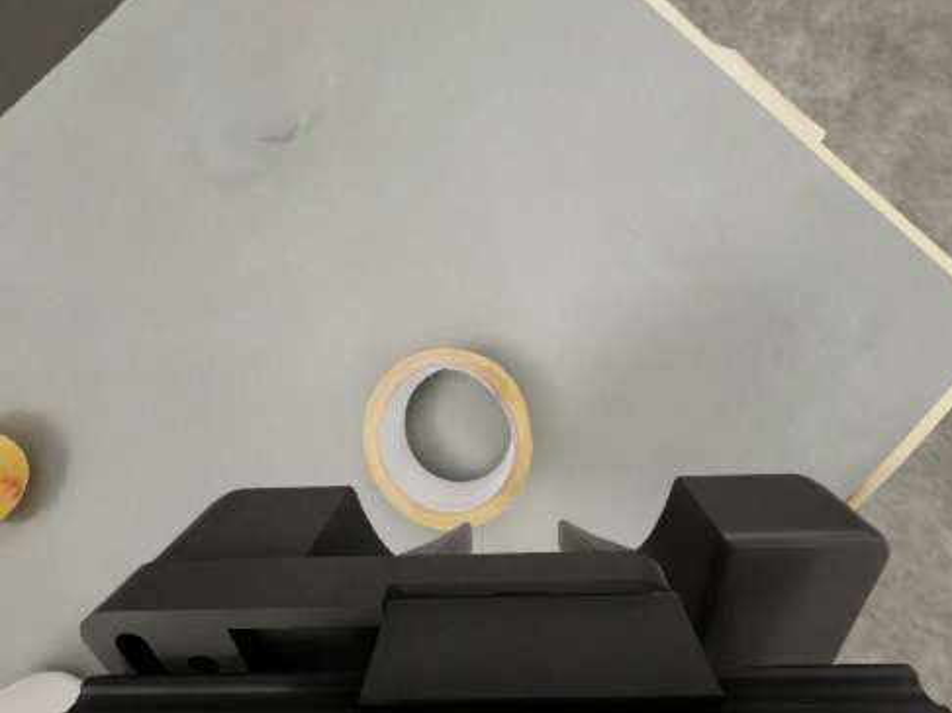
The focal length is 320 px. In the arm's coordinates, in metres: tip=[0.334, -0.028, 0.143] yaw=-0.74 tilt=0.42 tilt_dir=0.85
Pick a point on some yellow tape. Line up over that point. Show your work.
Yellow tape: at (461, 504)
Where the gripper would land: (513, 472)
Gap right in the picture ~ -0.029 m
Gap up in the picture ~ -0.005 m
Picture right, in the arm's axes = (cos(yaw), sin(yaw)) = (cos(-0.74), sin(-0.74)) = (0.738, -0.674)
Picture up, in the arm's axes = (-sin(yaw), cos(yaw)) = (0.674, 0.738)
Move = gap right * picture right + gap up * picture up = -0.029 * (0.738, -0.674) + (-0.005) * (0.674, 0.738) = (-0.025, 0.016) m
Target = tip + move = (0.334, -0.028) + (-0.025, 0.016) = (0.309, -0.012) m
Distance to move = sqrt((-0.025)**2 + 0.016**2) = 0.030 m
Lined up to begin with (within 0.02 m)? 0.030 >= 0.02, so no
